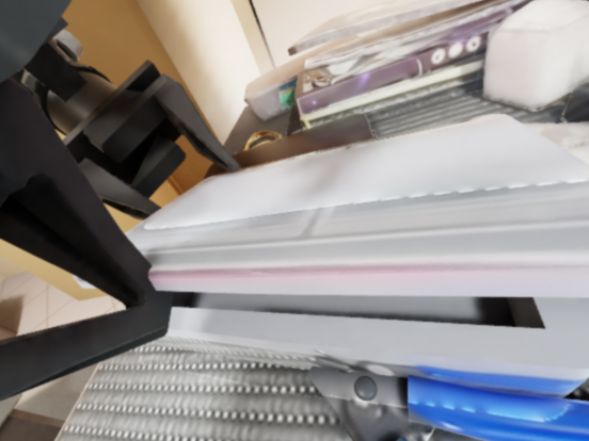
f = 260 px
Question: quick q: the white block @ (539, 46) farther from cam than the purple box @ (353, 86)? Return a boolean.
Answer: False

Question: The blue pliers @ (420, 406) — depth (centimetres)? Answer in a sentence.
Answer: The image puts the blue pliers @ (420, 406) at a depth of 7.6cm.

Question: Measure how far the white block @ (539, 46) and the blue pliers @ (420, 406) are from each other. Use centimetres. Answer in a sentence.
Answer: From the white block @ (539, 46) to the blue pliers @ (420, 406) it is 21.1cm.

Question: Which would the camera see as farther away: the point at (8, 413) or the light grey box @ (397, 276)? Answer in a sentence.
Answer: Of the point at (8, 413) and the light grey box @ (397, 276), the one sitting further away is the point at (8, 413).

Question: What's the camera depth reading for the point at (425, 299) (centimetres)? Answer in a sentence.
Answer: The distance from the camera to the point at (425, 299) is 10.6cm.

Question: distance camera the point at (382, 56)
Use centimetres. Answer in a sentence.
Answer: The distance between the lens and the point at (382, 56) is 23.3cm.

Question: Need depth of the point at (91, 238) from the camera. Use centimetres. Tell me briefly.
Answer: The point at (91, 238) lies at roughly 7.2cm from the camera.

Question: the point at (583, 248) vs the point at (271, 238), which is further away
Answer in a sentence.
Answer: In this photo, of the point at (583, 248) and the point at (271, 238), the more distant one is the point at (271, 238).

